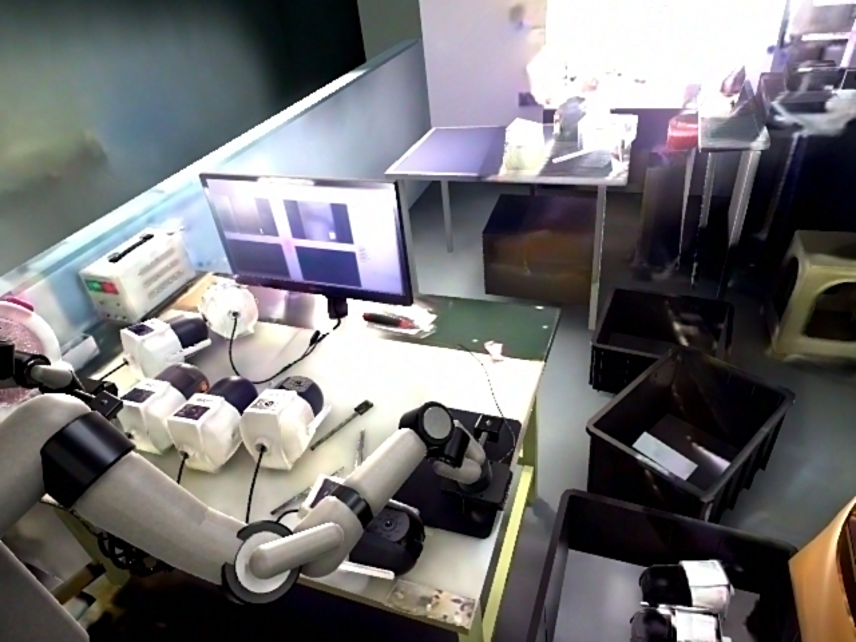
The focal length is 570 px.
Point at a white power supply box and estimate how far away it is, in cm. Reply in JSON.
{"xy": [127, 282], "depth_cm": 156.1}
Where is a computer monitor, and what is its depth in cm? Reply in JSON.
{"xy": [363, 230], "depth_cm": 135.5}
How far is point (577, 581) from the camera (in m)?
1.486
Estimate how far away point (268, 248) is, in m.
1.500
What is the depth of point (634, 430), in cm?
196.2
